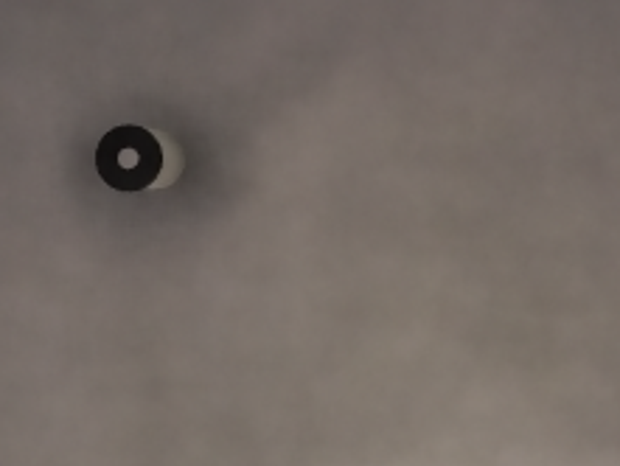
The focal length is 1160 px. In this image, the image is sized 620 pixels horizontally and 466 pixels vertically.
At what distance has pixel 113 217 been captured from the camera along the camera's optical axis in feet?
0.502

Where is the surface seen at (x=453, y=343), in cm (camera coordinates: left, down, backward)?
(-1.9, 1.5, -15.3)

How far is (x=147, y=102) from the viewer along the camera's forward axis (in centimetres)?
15.2

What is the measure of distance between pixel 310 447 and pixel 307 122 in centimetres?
4.3

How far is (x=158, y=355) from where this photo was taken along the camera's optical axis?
0.505 ft

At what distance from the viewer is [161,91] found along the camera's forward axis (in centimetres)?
15.2

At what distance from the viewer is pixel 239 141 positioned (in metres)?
0.152

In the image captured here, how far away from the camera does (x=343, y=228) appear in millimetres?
152

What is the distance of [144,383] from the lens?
15.4cm

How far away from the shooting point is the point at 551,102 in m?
0.150

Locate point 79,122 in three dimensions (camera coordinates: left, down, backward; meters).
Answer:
(0.030, -0.015, -0.153)

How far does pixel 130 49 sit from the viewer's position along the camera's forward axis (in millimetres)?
152

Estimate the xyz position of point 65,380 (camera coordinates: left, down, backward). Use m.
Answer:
(0.032, 0.019, -0.155)
